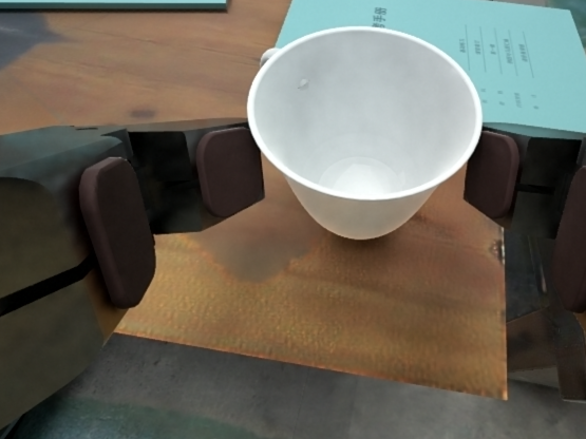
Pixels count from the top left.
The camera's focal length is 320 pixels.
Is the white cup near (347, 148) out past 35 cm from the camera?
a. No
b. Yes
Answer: a
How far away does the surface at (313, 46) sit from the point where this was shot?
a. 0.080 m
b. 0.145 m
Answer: b
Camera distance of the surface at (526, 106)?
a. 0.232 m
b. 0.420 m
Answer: a
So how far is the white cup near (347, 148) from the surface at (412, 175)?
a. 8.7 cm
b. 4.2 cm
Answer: b
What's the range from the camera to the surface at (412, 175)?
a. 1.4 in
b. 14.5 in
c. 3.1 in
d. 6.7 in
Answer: d
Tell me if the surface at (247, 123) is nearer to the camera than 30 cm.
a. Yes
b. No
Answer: a
